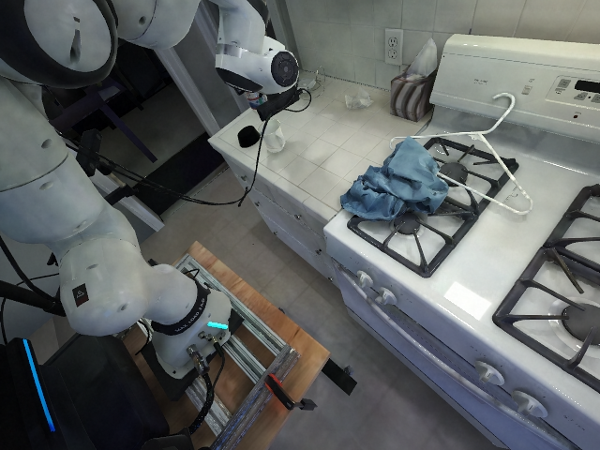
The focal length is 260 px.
Of the blue cloth near (388, 202) and pixel (454, 390), the one with the larger depth is pixel (454, 390).
Of pixel (345, 217) and pixel (70, 67), the one with the larger depth is pixel (345, 217).
Of the white clothes hanger near (477, 137) and pixel (36, 139), the one with the larger depth is the white clothes hanger near (477, 137).
